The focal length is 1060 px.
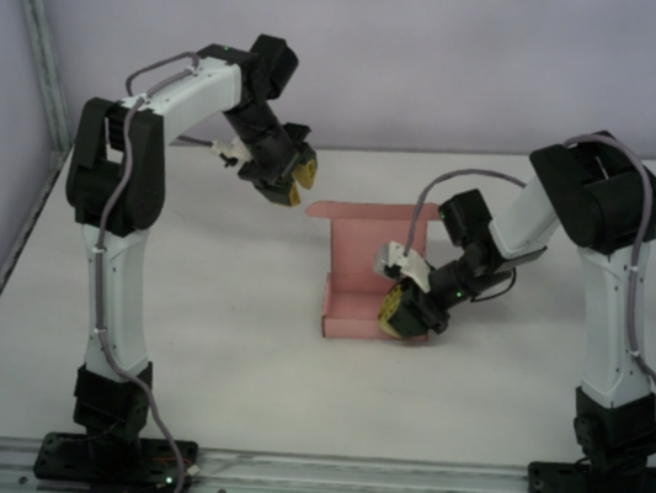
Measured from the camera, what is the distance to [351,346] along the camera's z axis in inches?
59.80

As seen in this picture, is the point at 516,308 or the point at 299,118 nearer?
the point at 516,308

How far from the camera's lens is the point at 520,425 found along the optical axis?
55.02 inches

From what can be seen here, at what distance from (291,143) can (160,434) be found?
42.5cm

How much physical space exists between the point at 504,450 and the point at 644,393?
9.13 inches

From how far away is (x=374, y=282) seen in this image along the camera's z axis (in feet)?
5.21

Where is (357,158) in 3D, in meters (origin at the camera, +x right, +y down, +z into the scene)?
(0.053, -0.157, 1.895)

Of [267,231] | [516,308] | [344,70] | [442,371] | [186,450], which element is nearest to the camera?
[186,450]

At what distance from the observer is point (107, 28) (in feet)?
6.05

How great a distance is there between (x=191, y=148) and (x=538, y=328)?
2.430ft

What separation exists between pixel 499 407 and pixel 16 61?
99.2 centimetres

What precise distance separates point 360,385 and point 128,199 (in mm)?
490

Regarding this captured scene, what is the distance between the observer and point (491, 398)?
1436 mm

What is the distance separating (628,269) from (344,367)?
48.9 centimetres

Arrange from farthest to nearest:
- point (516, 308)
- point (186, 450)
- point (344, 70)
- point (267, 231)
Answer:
1. point (344, 70)
2. point (267, 231)
3. point (516, 308)
4. point (186, 450)

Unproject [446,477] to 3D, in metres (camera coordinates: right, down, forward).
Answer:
(0.149, 0.290, 1.336)

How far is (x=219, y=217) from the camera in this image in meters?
1.77

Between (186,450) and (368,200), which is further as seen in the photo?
(368,200)

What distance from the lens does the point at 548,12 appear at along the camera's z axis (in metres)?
1.76

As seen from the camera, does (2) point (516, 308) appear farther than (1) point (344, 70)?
No

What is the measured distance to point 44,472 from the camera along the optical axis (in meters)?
1.31

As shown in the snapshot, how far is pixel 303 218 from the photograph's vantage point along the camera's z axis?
175.9 centimetres

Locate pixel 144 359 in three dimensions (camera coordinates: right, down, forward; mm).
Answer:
(-218, 134, 1257)
